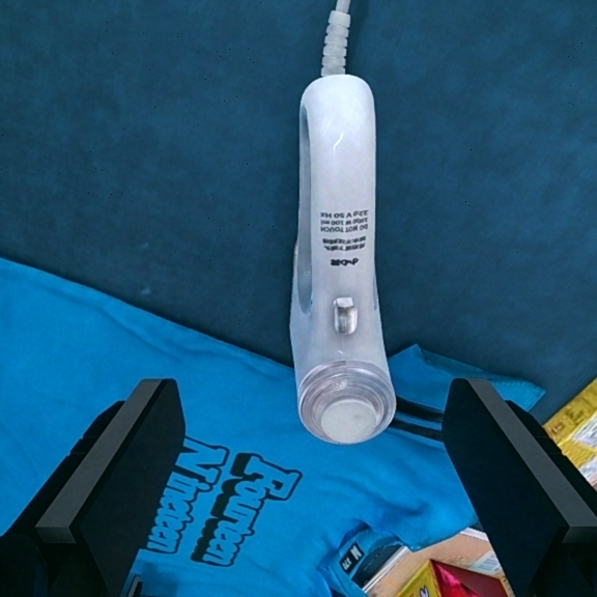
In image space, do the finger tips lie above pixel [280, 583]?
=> yes
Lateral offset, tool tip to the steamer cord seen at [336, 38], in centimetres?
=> 1.2 to the right
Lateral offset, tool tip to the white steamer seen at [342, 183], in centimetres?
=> 1.3 to the right
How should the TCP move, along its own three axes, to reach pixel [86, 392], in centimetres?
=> 20.3 to the left, 14.2 down, 17.1 forward
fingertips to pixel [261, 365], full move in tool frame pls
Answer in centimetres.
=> 4.1 to the left, 11.0 down, 16.8 forward
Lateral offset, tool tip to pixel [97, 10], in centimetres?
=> 12.1 to the left
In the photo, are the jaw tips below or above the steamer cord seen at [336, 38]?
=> below
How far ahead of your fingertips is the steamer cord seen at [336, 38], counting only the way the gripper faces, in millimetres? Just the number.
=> 126
